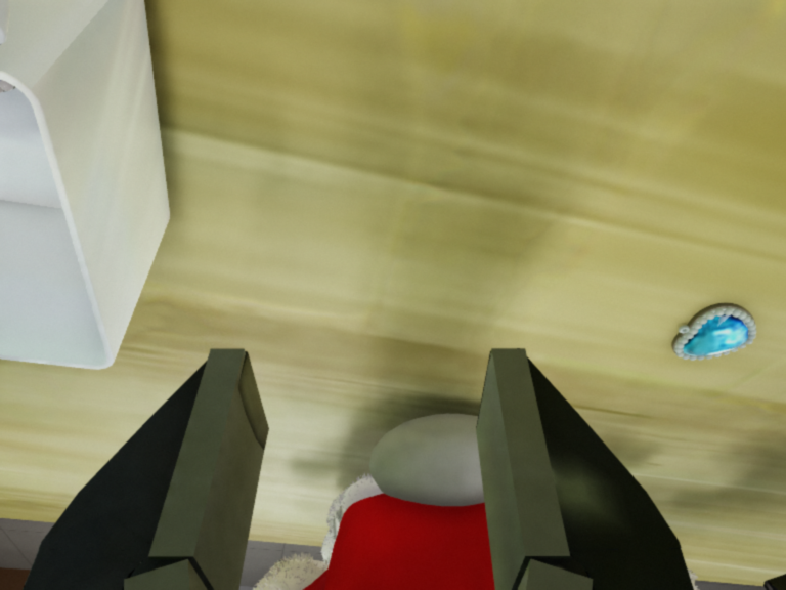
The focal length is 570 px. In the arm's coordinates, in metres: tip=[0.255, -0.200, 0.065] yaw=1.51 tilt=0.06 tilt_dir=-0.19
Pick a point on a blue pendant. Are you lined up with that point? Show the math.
Blue pendant: at (719, 320)
Where the gripper would land: (380, 137)
Error right in the picture ≈ 0.134 m
Error up in the picture ≈ -0.079 m
Picture right, in the arm's axes = (cos(yaw), sin(yaw)) = (cos(1.51), sin(1.51)) = (0.061, 0.998)
Picture up, in the arm's axes = (-sin(yaw), cos(yaw)) = (-0.998, 0.061)
Move = error right · picture right + error up · picture up = 0.134 · (0.061, 0.998) + (-0.079) · (-0.998, 0.061) = (0.087, 0.129) m
Goal = tip + move = (0.255, -0.200) + (0.087, 0.129) = (0.342, -0.071) m
Distance to move = √(0.087² + 0.129²) = 0.156 m
Lined up (within 0.02 m)? 0.156 ≥ 0.02, so no
